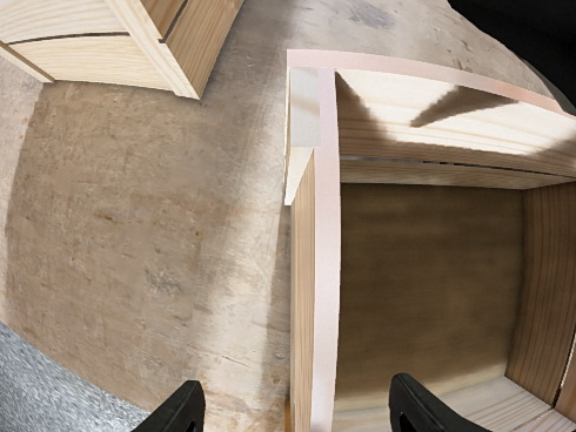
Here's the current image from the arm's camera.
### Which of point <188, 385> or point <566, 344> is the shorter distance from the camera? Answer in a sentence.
Point <188, 385> is closer.

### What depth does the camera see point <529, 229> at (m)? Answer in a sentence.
The depth is 0.292 m.

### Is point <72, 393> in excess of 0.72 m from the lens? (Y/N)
Y

